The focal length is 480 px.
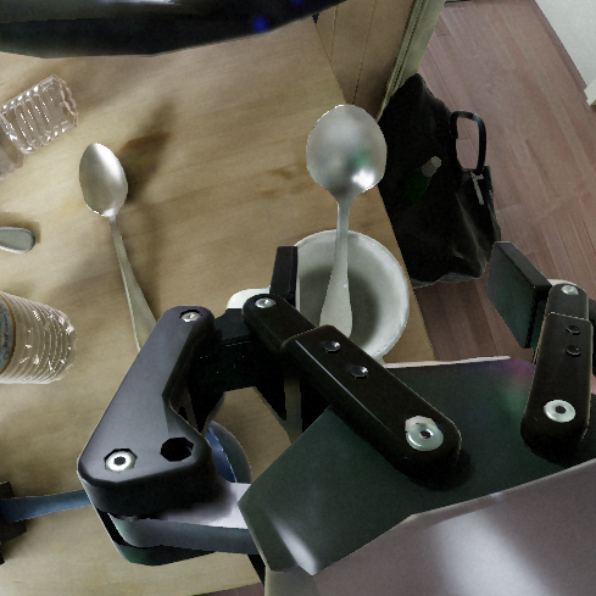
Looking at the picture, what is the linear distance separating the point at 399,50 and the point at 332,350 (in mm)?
952

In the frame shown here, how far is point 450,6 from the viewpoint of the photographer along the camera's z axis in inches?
57.60

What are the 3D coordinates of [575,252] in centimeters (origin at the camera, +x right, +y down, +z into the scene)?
(87.4, -12.5, 132.8)

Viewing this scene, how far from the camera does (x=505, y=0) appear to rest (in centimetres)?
147.6

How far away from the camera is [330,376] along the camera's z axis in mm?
88

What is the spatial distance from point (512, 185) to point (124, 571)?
1423 mm

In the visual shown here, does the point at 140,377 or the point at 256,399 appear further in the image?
the point at 256,399

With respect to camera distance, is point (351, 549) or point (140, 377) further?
point (140, 377)

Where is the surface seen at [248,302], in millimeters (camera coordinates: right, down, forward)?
(-12, 1, 119)

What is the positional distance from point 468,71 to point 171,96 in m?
1.362

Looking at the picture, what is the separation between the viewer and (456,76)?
141.5 centimetres

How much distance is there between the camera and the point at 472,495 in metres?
0.068

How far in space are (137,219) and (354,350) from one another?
13.12 inches

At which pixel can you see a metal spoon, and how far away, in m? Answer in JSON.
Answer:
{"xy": [346, 161], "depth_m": 0.250}

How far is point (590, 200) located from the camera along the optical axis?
4.445 feet

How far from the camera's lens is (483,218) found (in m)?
1.168

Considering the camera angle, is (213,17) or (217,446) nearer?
(213,17)

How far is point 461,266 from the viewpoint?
991mm
